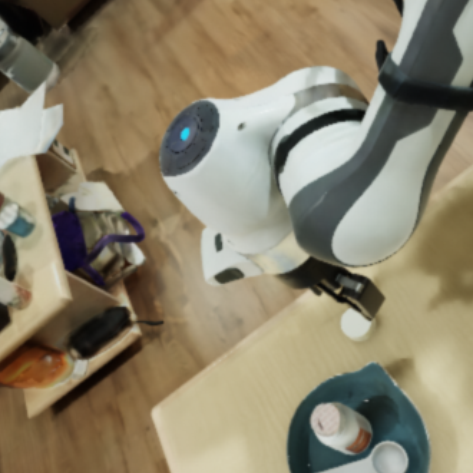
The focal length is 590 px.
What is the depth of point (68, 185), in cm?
246.4
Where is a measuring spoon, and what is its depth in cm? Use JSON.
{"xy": [389, 462], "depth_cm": 69.1}
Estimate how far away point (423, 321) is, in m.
0.754
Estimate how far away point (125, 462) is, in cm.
185.7
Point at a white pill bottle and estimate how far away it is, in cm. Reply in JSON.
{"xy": [338, 435], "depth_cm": 66.2}
